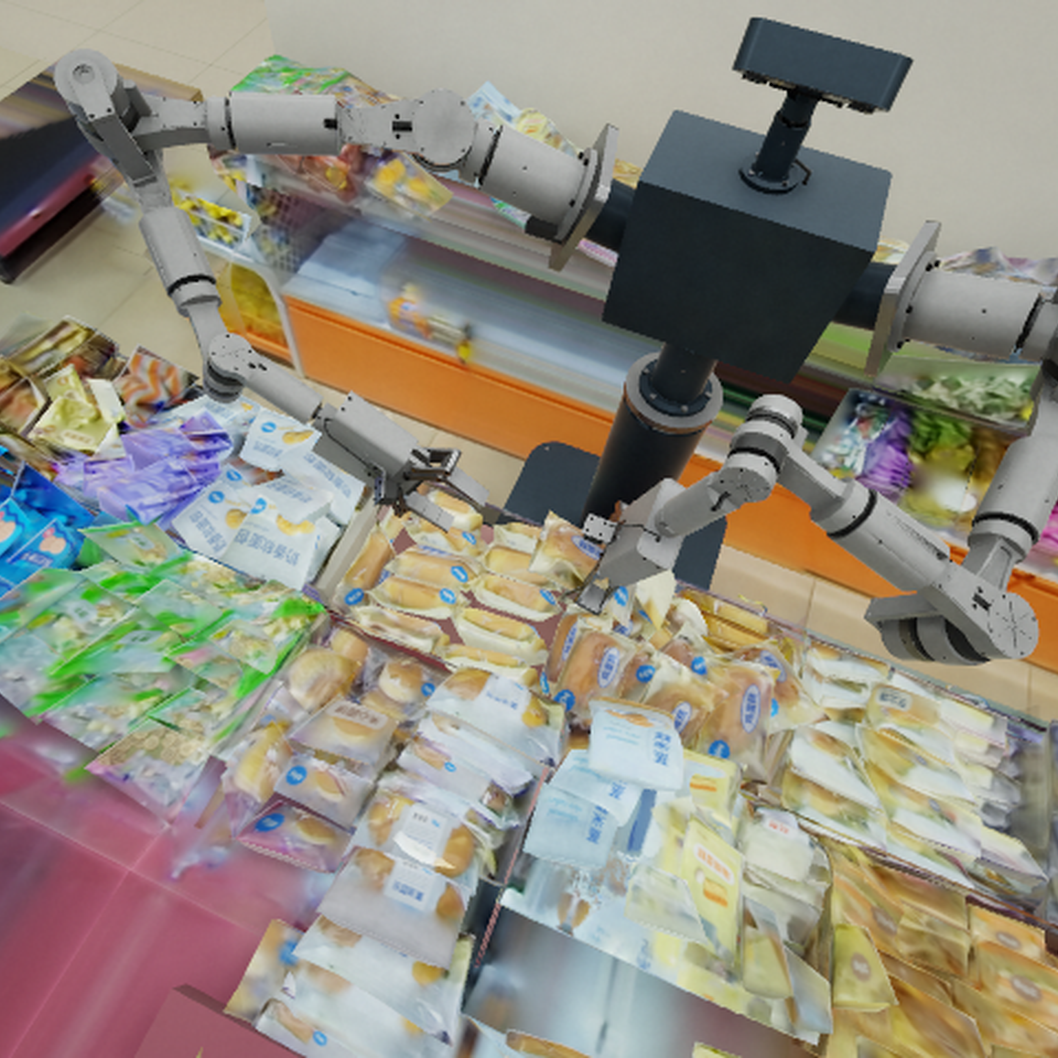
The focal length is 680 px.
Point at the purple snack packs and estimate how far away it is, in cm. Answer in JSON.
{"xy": [135, 512], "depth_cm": 90.0}
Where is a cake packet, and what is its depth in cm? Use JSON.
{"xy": [818, 750], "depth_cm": 85.1}
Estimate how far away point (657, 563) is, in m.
0.690
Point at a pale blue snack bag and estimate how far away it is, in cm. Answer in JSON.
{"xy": [565, 818], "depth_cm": 62.3}
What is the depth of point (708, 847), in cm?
69.6
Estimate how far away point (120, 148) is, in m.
0.728
